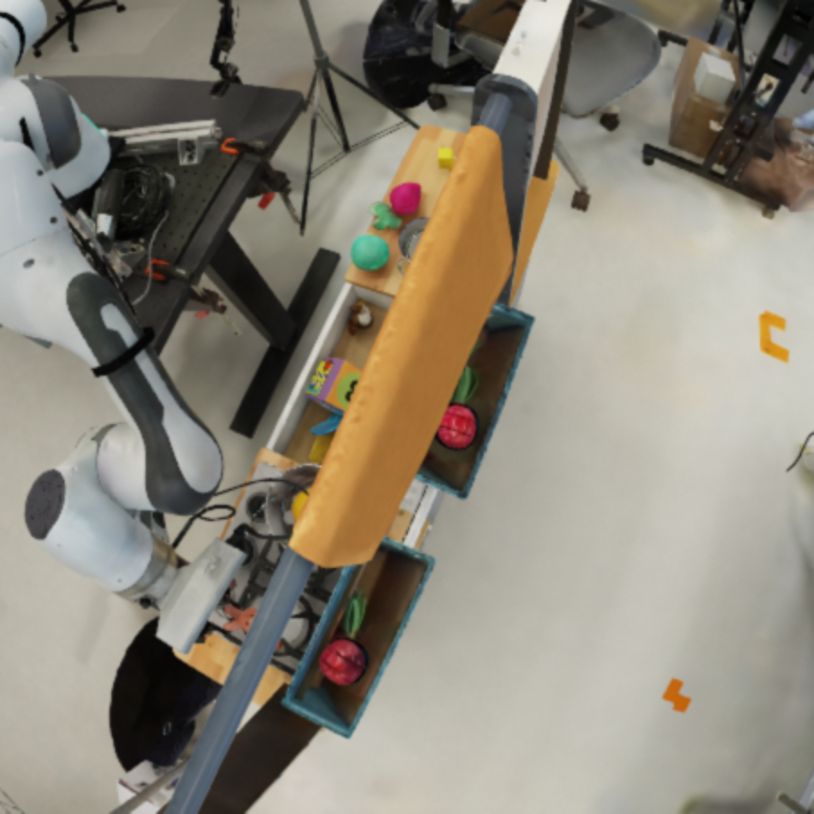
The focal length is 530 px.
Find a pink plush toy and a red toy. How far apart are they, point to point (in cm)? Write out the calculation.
Pink plush toy: at (399, 196), depth ≈ 92.2 cm
Red toy: at (342, 654), depth ≈ 60.3 cm
Offset in the image plane ≈ 68.1 cm
Depth offset = 92.2 − 60.3 = 31.9 cm
Straight-line distance = √(offset in the image plane² + depth offset²) = √(68.1² + 31.9²) = 75.2 cm
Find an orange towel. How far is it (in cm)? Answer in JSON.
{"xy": [342, 527], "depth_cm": 31.7}
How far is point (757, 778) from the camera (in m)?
0.929
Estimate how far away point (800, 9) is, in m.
0.750
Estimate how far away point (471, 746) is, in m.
1.146
